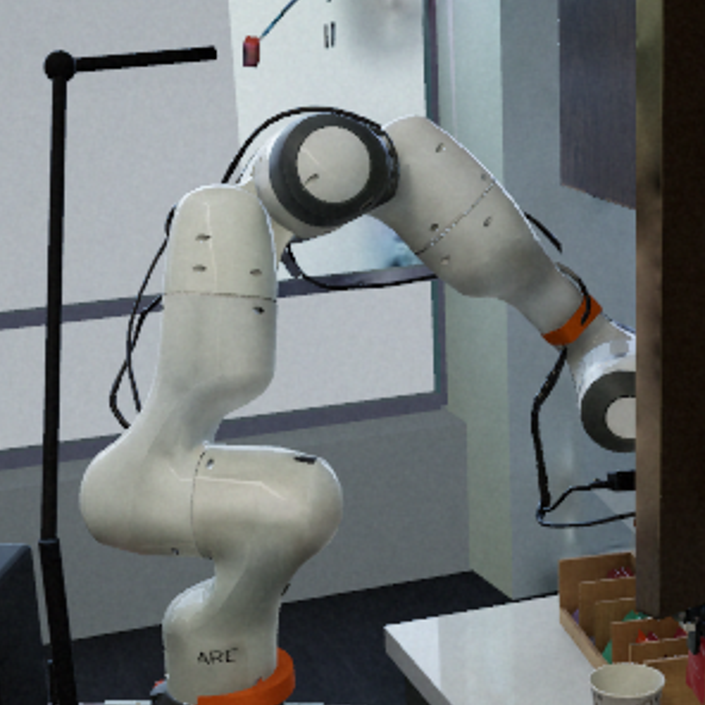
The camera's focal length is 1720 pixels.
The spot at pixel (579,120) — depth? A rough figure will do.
The camera is 7 ft from the spot at pixel (579,120).

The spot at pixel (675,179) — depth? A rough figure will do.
The camera is 3 ft from the spot at pixel (675,179).

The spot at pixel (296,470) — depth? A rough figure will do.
The camera is 5 ft from the spot at pixel (296,470).

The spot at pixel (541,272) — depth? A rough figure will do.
The camera is 6 ft from the spot at pixel (541,272).

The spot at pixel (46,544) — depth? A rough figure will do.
The camera is 6 ft from the spot at pixel (46,544).

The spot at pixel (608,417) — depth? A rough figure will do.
The camera is 6 ft from the spot at pixel (608,417).

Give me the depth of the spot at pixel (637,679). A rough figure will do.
About 7 ft.

